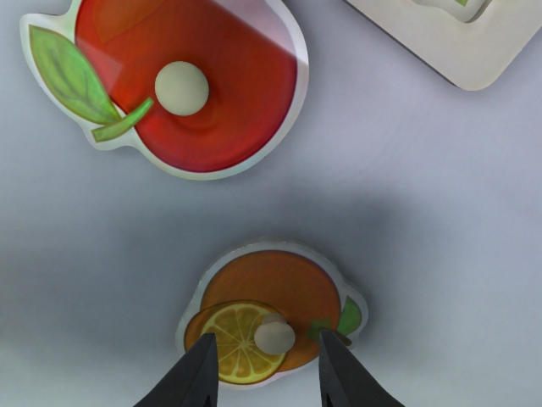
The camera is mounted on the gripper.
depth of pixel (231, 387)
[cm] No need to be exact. 16 centimeters or so.
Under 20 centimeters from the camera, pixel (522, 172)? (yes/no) yes
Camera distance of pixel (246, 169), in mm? The camera is 122 millimeters from pixel (246, 169).
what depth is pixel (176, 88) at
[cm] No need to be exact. Maybe 10 centimeters.
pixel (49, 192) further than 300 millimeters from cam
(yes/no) no
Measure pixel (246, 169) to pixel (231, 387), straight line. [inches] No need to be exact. Around 3 inches, point to point.
